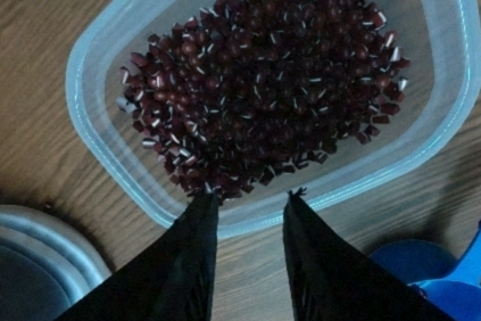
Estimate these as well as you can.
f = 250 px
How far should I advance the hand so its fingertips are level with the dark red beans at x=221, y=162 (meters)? 0.054
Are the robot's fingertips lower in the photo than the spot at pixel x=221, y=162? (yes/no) yes
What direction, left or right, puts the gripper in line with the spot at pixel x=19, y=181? left
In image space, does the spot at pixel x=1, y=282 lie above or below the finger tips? below
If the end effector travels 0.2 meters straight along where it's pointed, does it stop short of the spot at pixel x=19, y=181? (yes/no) no
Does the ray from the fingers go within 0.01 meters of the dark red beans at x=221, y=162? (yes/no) no
